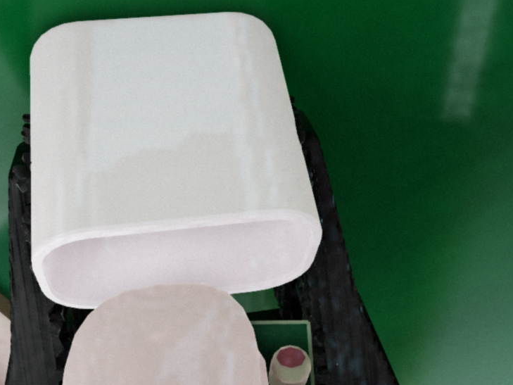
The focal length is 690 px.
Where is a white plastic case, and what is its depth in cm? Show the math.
Location: (113, 110)
Edges: (31, 168), (302, 151)
Size in the image = √((302 - 31)² + (168 - 151)²) = 272 px
Actual size ≈ 4.2 cm
Distance from the camera = focal length · actual size / size in the image = 690 · 4.2 / 272 = 10.7 cm
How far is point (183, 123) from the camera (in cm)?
10.8
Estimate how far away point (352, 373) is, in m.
0.126
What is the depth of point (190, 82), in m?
0.112
